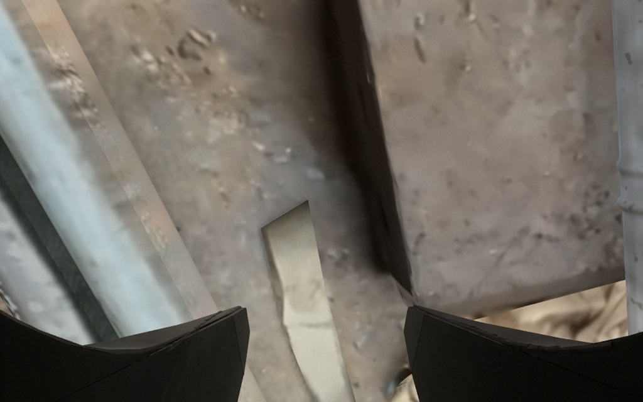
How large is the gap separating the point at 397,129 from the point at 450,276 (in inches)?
2.90

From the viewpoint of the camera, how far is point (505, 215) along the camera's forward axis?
7.59 inches

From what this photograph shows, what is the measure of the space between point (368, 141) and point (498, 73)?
7.0 centimetres

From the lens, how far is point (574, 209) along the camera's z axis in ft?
0.646

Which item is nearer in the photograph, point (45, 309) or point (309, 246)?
point (45, 309)

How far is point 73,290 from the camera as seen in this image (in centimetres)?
19.3

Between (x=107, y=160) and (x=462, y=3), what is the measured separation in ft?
0.554

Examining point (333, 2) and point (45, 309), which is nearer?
point (45, 309)

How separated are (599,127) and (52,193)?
248mm

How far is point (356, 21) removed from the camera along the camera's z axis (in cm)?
18.4

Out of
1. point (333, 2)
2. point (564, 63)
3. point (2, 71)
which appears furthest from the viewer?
point (333, 2)

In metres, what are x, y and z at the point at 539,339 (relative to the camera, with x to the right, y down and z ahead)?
(0.035, 0.022, 0.065)

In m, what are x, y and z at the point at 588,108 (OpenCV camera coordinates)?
(0.124, -0.043, 0.190)

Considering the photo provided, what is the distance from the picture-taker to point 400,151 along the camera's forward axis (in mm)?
182

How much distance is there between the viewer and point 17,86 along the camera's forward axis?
0.167m

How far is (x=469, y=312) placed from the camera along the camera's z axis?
19.8 cm

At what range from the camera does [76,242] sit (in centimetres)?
18.1
